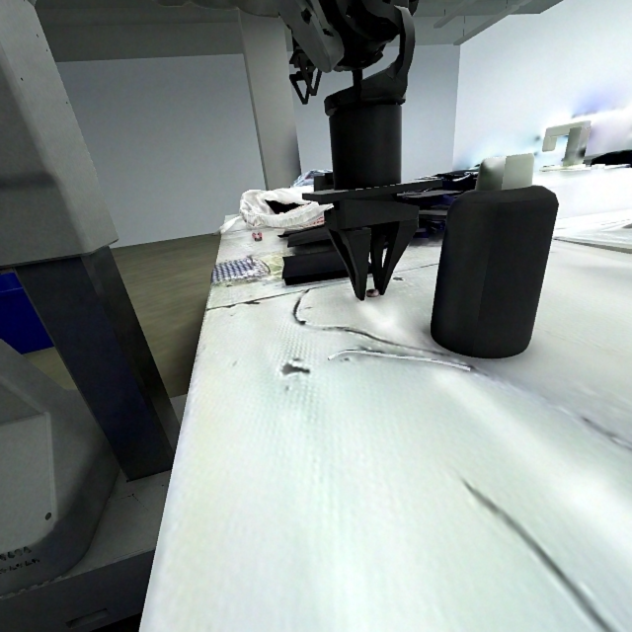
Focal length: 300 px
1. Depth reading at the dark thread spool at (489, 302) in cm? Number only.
17.4
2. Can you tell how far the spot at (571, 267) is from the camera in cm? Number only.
31.5
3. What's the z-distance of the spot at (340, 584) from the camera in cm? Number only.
9.4
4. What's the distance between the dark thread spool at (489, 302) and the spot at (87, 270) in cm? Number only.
64.2
